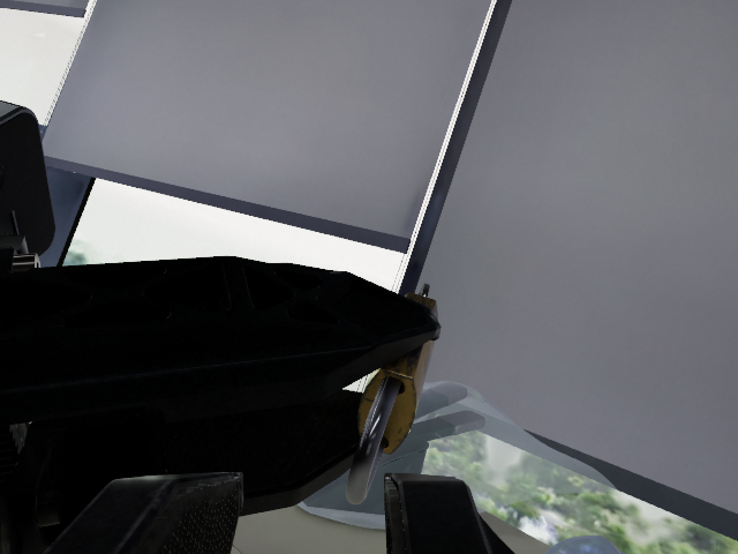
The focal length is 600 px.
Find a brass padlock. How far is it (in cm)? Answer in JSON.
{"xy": [384, 389], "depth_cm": 10.8}
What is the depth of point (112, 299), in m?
0.090
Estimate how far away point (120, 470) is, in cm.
11.9
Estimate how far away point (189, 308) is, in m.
0.091
